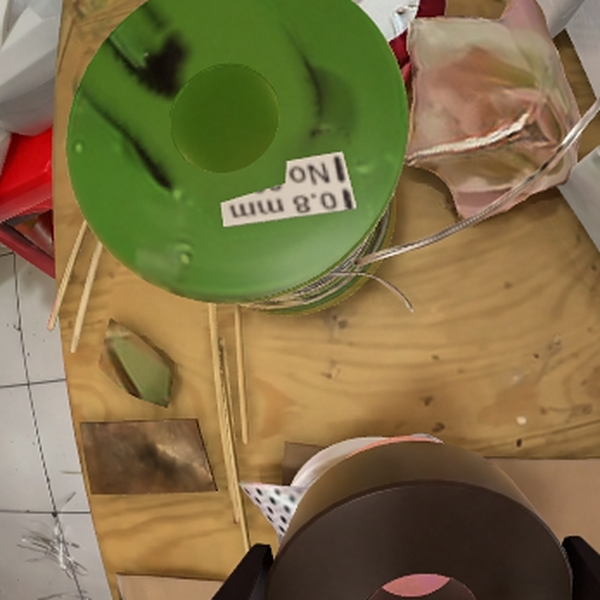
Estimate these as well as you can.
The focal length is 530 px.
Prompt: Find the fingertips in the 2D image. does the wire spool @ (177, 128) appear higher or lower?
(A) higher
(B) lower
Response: A

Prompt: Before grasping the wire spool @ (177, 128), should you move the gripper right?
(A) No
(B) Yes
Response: A

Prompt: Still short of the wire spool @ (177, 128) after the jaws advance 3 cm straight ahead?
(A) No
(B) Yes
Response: B

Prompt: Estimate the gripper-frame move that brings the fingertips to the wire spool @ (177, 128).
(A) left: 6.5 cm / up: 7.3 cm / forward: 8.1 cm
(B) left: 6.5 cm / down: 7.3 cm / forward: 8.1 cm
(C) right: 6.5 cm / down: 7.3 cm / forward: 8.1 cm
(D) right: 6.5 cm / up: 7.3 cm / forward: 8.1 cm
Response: A

